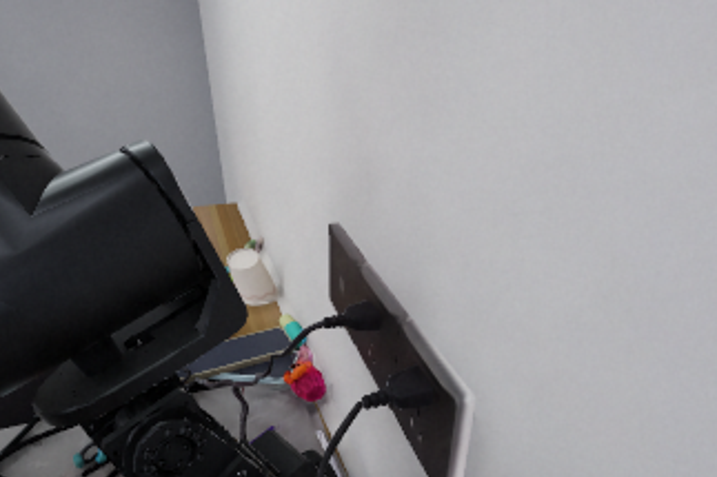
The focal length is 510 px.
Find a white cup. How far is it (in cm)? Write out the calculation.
Position in the image: (249, 269)
Opposite edges: (237, 250), (264, 303)
Apparent size = sqrt((264 - 237)**2 + (303 - 250)**2) = 59 px
Physical size ~ 10.2 cm
Depth = focal length * physical size / apparent size = 510 * 10.2 / 59 = 88.2 cm
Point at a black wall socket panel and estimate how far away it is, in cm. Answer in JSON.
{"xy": [431, 444], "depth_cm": 32.7}
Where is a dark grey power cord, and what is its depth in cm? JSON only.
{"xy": [405, 382], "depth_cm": 31.7}
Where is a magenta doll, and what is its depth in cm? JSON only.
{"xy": [311, 384], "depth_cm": 64.0}
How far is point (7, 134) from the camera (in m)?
0.224
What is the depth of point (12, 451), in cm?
55.1
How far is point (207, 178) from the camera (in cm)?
169.7
